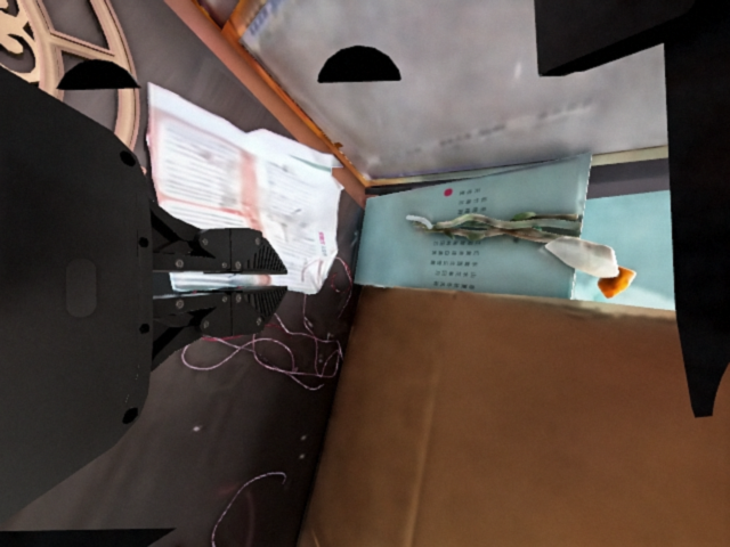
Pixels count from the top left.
**Question:** depth from camera for the point at (280, 218)
A) 154 mm
B) 611 mm
C) 386 mm
D) 244 mm
**Answer:** D

**Question:** Please tell me the depth of the point at (647, 267) as seen from the camera.
A) 458 mm
B) 224 mm
**Answer:** B

**Question:** How far into the scene is the point at (374, 14), counting from the camera?
A) 167 mm
B) 27 mm
C) 91 mm
D) 49 mm
**Answer:** A

**Question:** Let me know the depth of the point at (277, 410).
A) 588 mm
B) 66 mm
C) 138 mm
D) 284 mm
**Answer:** D

**Question:** I'm checking: the point at (645, 180) further than 180 mm from the camera?
A) Yes
B) No
**Answer:** A

**Question:** Of the point at (680, 537) and the point at (143, 147), is the latter farther from the camera?
A) Yes
B) No
**Answer:** A

